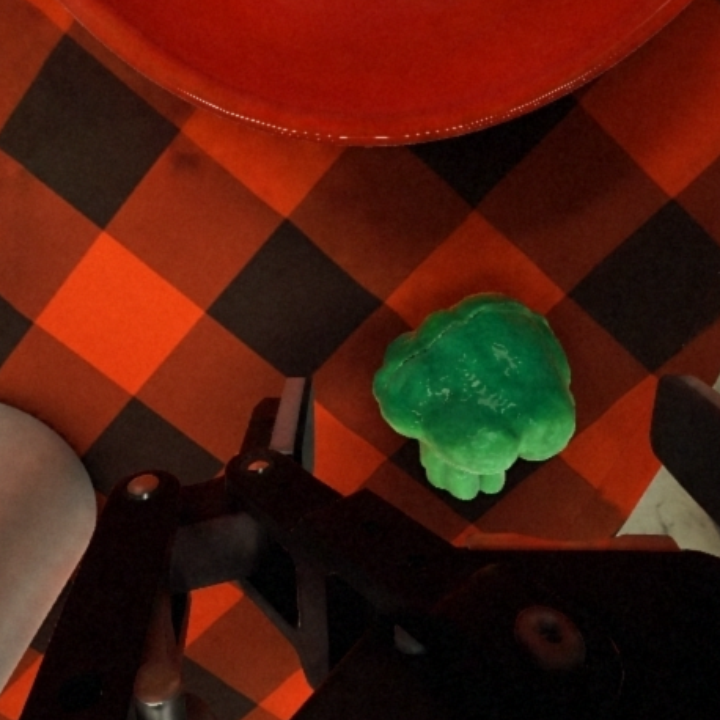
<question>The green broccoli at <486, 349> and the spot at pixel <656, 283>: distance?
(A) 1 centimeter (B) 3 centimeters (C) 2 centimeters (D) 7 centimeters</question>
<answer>D</answer>
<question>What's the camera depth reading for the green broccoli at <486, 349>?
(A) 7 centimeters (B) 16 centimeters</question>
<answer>B</answer>
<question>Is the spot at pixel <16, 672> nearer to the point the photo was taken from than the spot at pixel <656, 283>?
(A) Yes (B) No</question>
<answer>B</answer>
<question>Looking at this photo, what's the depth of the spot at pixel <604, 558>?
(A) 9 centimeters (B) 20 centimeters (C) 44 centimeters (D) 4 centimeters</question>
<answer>A</answer>
